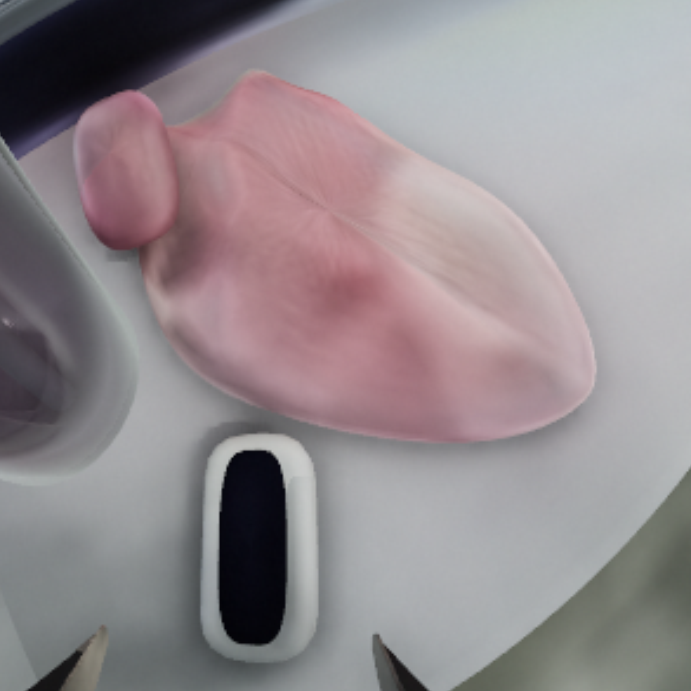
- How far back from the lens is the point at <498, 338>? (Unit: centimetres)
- about 13.2 cm
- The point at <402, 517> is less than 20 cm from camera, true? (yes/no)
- yes
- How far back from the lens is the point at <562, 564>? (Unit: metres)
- about 0.123 m
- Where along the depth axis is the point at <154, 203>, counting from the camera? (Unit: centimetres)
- about 15.4 cm
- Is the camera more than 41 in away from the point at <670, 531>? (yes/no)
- no
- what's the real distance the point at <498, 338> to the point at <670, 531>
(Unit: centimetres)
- about 54.3 cm
